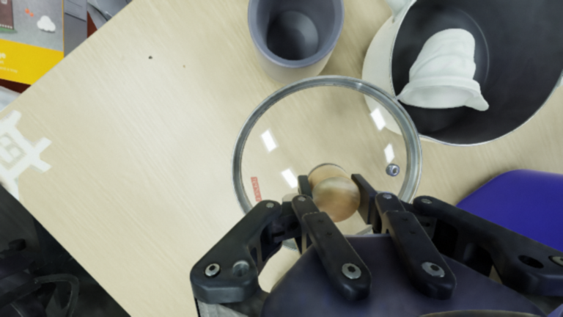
Looking at point <105, 313> and point <459, 107>, the one further back is point <105, 313>.
Looking through the camera, point <502, 168> is about 11.7 in away.
Point <511, 46> lies at roughly 9.3 in from the camera.
Comparing how far point <352, 257> and point <311, 62> are from the camera, the nearer is point <352, 257>.
In this image, the depth of point <421, 279> is roughly 2.5 in.
The estimated distance from point <502, 168> to point <105, 313> is 75.5 in.
Point <421, 279> and point <311, 62> are 7.1 in apart.
